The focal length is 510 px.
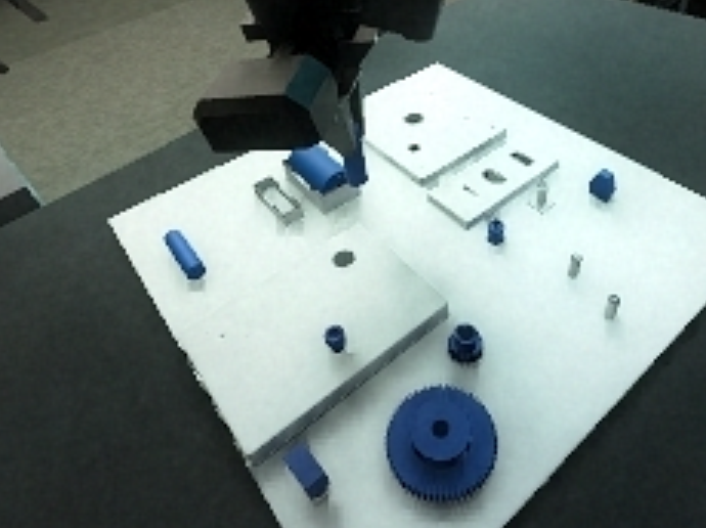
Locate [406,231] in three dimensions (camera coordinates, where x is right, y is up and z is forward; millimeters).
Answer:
(49, 31, 404)

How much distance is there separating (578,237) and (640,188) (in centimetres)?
8.3

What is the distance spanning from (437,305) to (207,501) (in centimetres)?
17.1

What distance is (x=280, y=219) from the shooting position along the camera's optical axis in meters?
0.433

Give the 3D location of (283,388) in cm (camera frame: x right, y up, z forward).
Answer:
(-3.5, -6.9, 32.1)

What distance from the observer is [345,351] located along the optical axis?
329mm

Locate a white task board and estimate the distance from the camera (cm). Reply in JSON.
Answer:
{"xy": [253, 222], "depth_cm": 44.0}

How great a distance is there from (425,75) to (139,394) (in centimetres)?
42.3

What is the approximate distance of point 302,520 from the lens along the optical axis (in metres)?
0.287

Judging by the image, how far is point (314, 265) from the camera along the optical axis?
37.9 centimetres

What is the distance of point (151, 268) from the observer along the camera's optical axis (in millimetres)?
424

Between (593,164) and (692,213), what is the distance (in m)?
0.091

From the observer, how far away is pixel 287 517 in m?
0.290

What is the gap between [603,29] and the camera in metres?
0.585

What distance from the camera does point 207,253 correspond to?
42.5 centimetres
